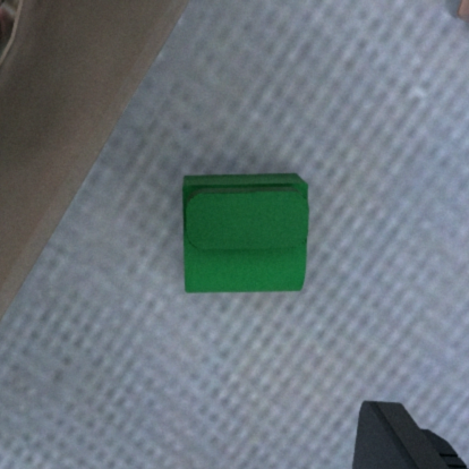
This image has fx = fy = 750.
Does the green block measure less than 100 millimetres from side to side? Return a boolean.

true

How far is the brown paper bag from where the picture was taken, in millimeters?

226

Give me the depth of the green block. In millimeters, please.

361

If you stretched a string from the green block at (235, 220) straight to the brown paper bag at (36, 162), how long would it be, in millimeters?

153

